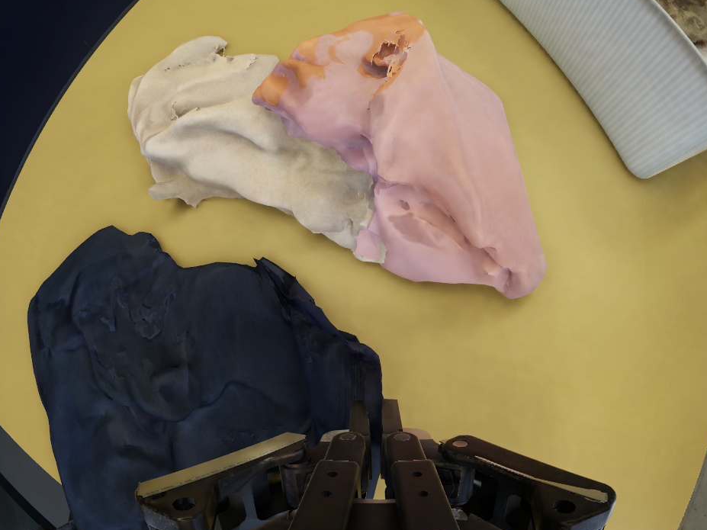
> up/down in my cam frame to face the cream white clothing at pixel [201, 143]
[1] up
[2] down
1
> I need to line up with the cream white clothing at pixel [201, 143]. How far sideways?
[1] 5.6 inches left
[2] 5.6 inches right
1
